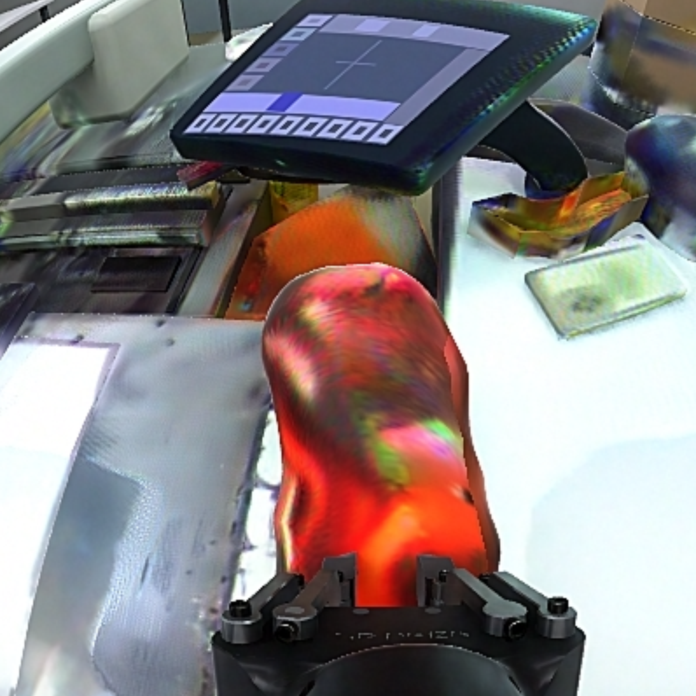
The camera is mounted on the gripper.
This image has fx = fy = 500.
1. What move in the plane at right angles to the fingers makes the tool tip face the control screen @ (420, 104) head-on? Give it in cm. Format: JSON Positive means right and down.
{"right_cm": 3.0, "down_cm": -29.5}
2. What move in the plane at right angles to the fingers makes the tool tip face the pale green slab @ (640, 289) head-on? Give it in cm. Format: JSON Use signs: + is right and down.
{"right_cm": 27.9, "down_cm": -19.8}
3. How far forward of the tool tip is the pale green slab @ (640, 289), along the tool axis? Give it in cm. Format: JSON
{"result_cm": 22.9}
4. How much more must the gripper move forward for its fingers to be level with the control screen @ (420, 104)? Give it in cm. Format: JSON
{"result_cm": 9.0}
